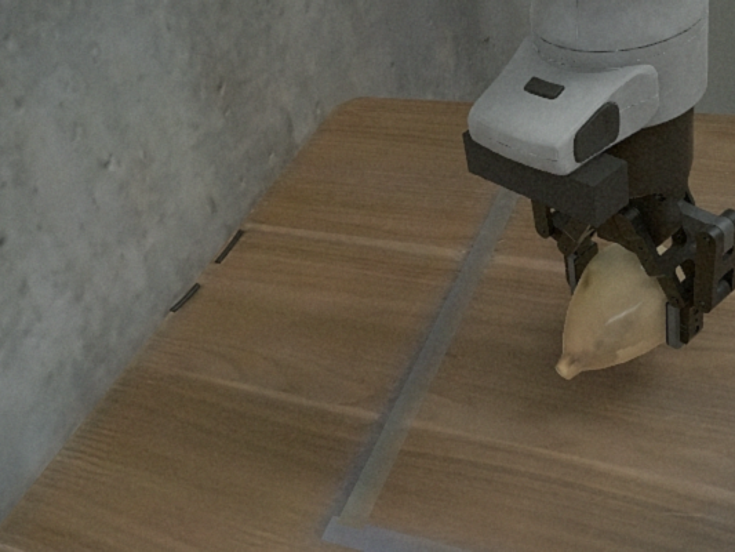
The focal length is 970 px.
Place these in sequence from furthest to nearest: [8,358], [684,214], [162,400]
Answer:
[162,400], [8,358], [684,214]

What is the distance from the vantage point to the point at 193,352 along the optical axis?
0.752 metres

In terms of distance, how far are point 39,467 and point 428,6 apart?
71.7cm

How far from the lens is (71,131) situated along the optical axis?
2.248 ft

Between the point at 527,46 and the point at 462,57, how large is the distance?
0.768 metres

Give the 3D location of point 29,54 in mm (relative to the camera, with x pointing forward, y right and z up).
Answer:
(645, -225, 147)

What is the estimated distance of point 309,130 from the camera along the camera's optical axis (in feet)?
3.146

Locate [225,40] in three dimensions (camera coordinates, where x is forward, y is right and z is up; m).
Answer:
(0.826, -0.121, 0.200)

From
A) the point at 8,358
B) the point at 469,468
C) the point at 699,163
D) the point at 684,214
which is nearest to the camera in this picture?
the point at 684,214

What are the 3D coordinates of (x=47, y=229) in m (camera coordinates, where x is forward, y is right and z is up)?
(0.677, -0.223, 0.032)

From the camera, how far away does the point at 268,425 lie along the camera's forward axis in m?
0.677

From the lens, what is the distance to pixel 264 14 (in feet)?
2.854

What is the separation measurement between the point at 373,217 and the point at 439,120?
0.494ft

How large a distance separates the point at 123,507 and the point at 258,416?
0.358 ft

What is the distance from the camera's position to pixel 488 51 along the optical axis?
133.4 cm

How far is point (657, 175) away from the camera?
52.1cm

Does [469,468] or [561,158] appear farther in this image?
[469,468]

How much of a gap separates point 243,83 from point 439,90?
0.411m

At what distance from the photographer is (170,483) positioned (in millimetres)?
656

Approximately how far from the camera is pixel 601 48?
0.468 m

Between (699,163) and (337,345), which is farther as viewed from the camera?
(699,163)

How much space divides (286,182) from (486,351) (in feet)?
1.004

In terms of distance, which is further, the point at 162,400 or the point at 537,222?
the point at 162,400
